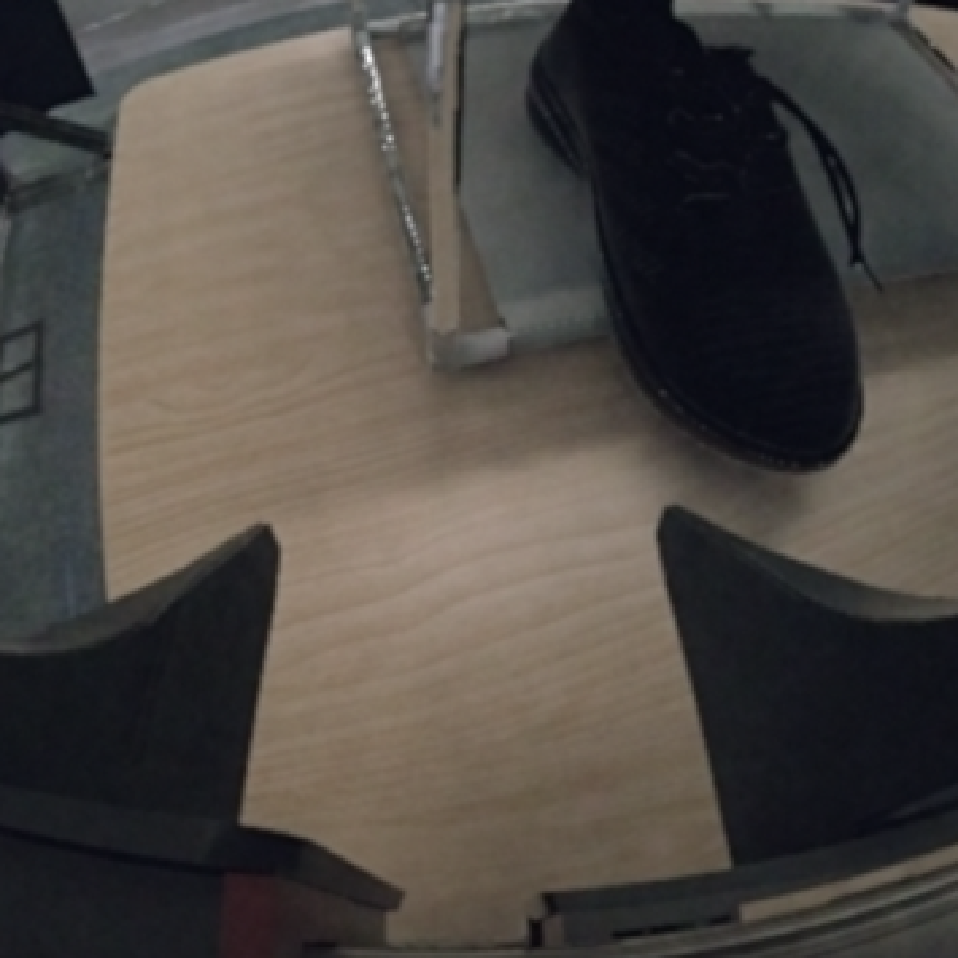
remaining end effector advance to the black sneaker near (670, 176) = 13.9 cm
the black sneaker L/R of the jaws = right
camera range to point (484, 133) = 35.1 cm
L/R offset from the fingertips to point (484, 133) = 1.9 cm to the right
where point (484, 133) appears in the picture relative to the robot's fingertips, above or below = above
